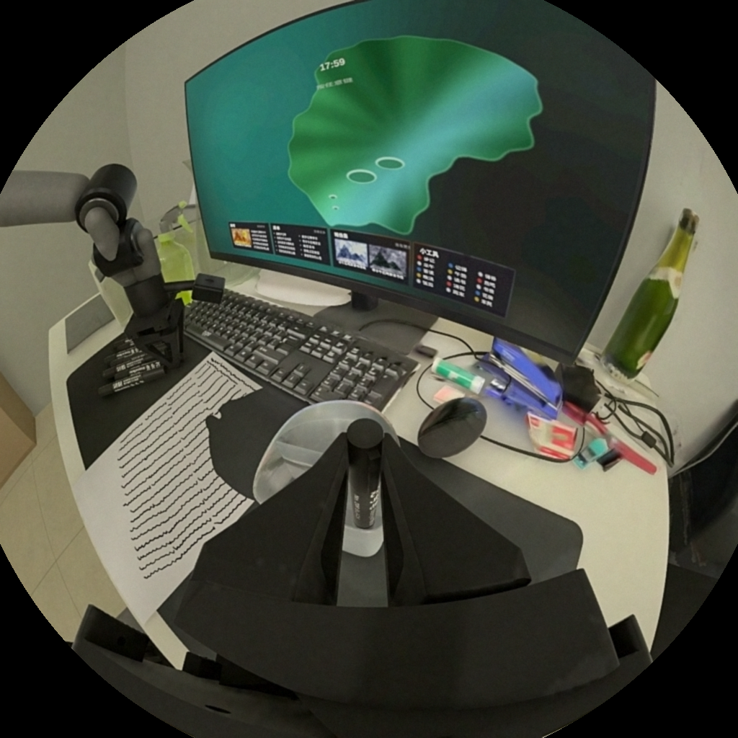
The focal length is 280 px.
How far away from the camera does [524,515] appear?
22.0 cm

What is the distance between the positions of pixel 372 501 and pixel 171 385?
34.5 centimetres

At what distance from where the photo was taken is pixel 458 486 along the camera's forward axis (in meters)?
0.248

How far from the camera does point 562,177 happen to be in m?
0.152

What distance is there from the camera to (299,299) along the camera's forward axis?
1.520ft

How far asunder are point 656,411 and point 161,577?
2.256ft

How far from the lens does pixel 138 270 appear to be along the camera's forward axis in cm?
23.8

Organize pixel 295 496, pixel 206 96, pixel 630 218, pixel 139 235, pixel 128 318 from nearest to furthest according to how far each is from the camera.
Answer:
1. pixel 295 496
2. pixel 630 218
3. pixel 139 235
4. pixel 206 96
5. pixel 128 318

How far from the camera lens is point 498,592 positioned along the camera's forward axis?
0.034m

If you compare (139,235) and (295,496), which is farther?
(139,235)

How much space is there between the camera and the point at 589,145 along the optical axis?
4.76 inches

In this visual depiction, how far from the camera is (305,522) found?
4.9 cm

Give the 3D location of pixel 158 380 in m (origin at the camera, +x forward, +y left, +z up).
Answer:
(0.336, 0.311, -0.017)

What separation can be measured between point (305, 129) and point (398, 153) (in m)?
0.117

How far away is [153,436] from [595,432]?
561 mm

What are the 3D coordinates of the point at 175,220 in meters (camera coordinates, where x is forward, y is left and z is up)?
(0.391, 0.366, 0.281)

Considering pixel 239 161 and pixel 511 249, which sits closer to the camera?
pixel 511 249
